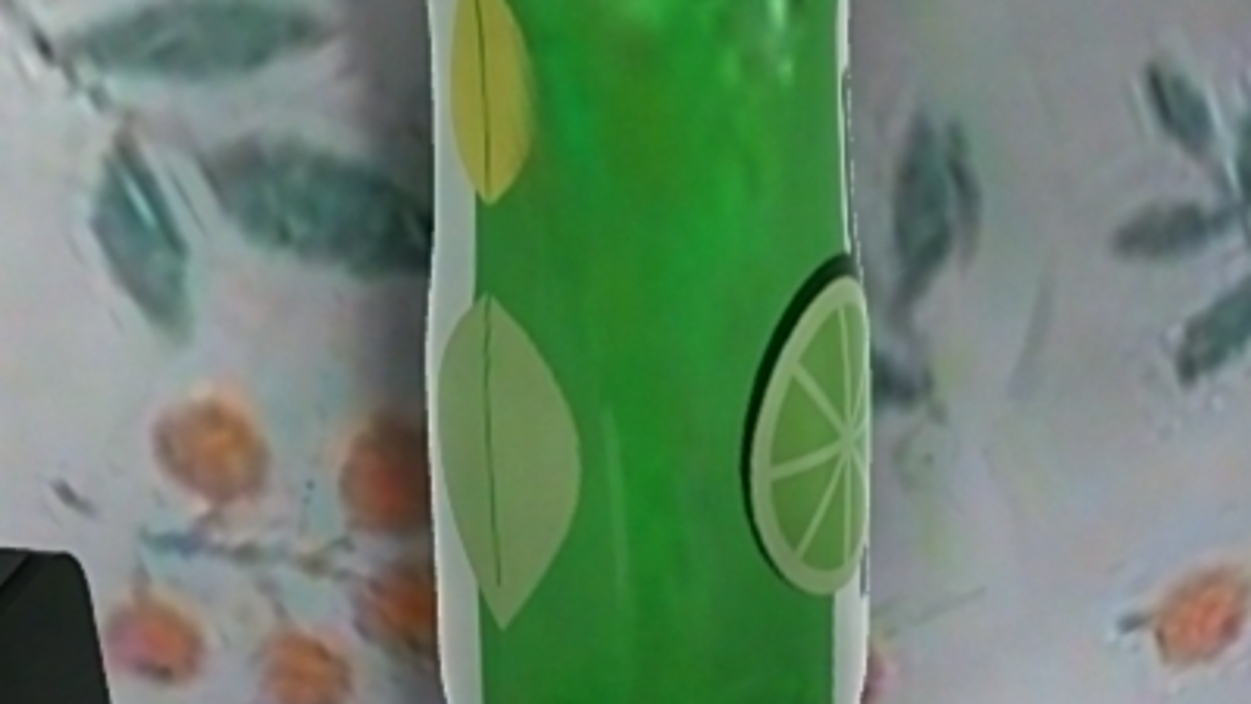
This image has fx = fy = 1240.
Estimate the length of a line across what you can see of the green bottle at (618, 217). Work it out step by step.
True size ≈ 5.1 cm
Edges: (434, 217), (853, 217)
Apparent size = 853 - 434 = 419 px
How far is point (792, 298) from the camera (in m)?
0.142
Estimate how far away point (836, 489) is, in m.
0.150
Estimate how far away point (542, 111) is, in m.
0.136
